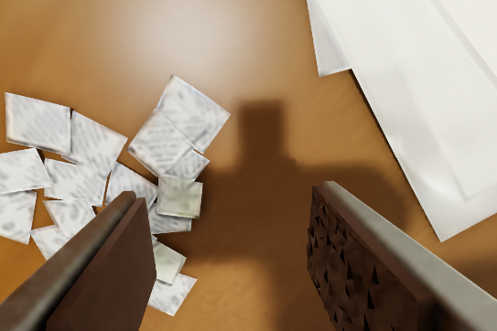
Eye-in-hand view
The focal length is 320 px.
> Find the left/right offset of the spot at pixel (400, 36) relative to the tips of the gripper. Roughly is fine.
4 inches to the right
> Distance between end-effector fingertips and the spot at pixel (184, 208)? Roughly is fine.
5 inches
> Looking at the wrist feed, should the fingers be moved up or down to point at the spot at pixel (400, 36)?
Up
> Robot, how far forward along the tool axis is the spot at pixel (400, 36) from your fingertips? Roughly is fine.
4 inches
